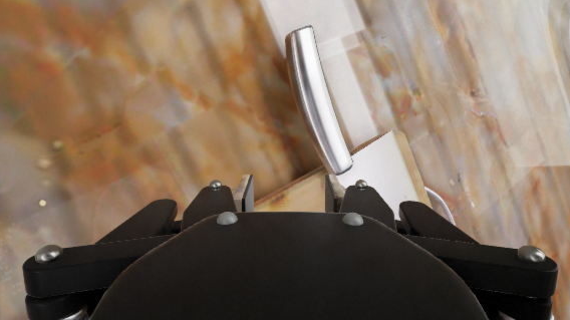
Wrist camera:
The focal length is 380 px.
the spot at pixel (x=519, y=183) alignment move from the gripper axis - Right 0.276 meters, then down 0.071 meters.
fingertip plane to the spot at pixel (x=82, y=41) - 0.069 meters.
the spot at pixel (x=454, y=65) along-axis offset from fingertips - 0.238 meters.
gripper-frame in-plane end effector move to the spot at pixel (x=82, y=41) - Left 0.134 meters, then up 0.081 meters.
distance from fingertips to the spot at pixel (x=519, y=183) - 0.378 meters.
